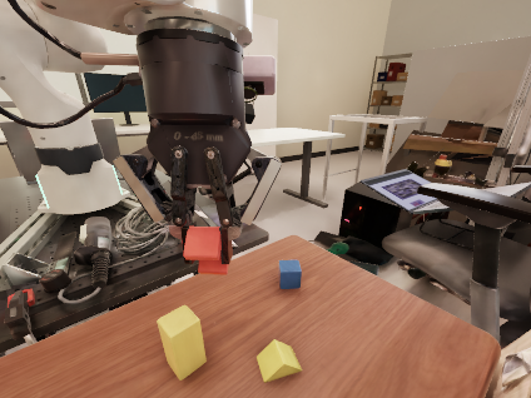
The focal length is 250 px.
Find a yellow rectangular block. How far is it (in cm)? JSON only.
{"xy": [178, 339], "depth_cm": 22.4}
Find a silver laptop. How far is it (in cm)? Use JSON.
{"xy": [401, 193], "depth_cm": 100.7}
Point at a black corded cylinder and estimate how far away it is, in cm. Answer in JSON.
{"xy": [100, 250], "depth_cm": 45.1}
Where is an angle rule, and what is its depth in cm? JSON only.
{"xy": [59, 270], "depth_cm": 40.3}
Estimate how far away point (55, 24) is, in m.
0.459
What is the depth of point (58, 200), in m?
0.558
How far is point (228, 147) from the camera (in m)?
0.201
